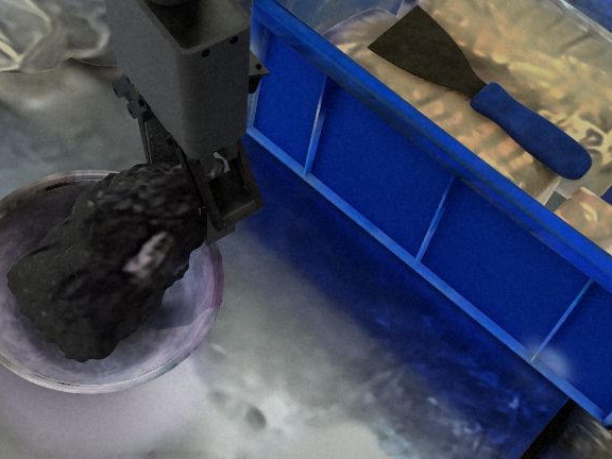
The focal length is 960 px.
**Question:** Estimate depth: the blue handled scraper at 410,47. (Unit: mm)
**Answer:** It's 787 mm away.

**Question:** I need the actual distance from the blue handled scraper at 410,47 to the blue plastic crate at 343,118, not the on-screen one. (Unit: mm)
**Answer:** I'd say 93 mm.

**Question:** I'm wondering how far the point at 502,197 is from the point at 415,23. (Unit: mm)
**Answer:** Around 211 mm.

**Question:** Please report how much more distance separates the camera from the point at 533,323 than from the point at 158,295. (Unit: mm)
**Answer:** Estimated 96 mm.

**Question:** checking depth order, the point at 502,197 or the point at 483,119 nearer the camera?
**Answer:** Looks like the point at 502,197.

